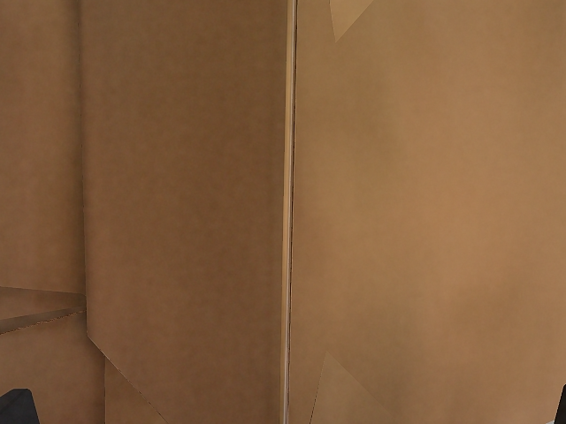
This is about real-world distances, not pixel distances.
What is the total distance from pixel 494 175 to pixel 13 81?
182mm

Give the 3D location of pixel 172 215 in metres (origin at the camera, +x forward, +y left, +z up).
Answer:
(0.174, 0.033, -0.001)

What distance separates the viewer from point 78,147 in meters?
0.252

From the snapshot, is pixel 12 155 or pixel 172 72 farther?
pixel 12 155

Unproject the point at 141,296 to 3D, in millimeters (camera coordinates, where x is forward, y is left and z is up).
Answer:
(201, 48, -29)

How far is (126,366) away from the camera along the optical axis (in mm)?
218

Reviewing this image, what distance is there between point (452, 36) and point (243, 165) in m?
0.061

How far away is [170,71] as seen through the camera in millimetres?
168

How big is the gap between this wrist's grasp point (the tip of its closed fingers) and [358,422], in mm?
44

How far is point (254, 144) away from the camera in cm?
13.2

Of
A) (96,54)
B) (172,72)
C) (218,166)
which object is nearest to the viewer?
(218,166)

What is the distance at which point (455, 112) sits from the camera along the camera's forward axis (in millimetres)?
150

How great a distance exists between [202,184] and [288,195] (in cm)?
3.9

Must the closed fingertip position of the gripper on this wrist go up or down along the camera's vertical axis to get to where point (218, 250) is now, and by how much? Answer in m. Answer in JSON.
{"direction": "up", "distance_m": 0.027}

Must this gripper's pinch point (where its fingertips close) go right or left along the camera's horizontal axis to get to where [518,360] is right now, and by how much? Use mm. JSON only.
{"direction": "right", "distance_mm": 69}

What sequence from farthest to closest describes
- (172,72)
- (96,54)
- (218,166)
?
(96,54)
(172,72)
(218,166)

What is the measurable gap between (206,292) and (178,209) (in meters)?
0.027

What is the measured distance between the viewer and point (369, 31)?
0.132m

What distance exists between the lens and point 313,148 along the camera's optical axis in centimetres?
12.8

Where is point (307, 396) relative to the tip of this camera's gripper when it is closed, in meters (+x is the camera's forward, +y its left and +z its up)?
(0.028, -0.003, -0.006)

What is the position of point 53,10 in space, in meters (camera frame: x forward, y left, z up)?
(0.238, 0.092, 0.081)

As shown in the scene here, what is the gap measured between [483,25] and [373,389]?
0.096m

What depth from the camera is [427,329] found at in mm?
155

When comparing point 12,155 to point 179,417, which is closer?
point 179,417

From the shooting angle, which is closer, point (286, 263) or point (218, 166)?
point (286, 263)

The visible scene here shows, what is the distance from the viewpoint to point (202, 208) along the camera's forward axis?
0.156 metres

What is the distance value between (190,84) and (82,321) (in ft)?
0.499
